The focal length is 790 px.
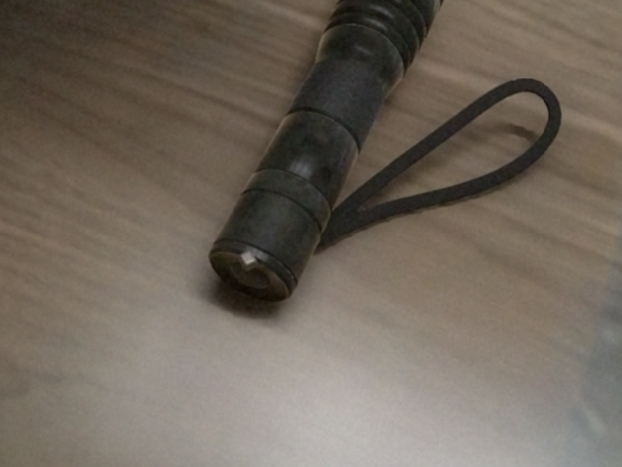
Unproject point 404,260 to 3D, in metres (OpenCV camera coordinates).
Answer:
(0.028, 0.008, 0.232)

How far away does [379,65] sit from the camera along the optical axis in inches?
9.37

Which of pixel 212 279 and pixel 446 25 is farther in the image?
pixel 446 25

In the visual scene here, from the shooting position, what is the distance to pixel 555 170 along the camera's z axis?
0.824 feet

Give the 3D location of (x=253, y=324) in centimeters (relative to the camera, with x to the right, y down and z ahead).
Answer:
(-1.6, 2.5, 22.0)

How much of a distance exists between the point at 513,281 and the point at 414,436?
0.056 meters

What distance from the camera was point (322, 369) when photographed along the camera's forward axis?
21.4 centimetres

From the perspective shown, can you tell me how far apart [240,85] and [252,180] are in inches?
2.29

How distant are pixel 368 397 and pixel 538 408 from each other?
0.045 metres

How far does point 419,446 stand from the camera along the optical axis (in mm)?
204

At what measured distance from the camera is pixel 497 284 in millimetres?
229

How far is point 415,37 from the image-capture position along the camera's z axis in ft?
0.816

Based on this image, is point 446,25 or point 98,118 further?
point 446,25

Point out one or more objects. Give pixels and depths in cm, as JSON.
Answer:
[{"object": "black flashlight", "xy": [379, 3], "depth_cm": 24.3}]

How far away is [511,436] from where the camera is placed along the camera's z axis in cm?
20.7

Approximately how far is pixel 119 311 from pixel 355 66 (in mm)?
99

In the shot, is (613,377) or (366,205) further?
(366,205)

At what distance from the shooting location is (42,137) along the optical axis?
0.818ft
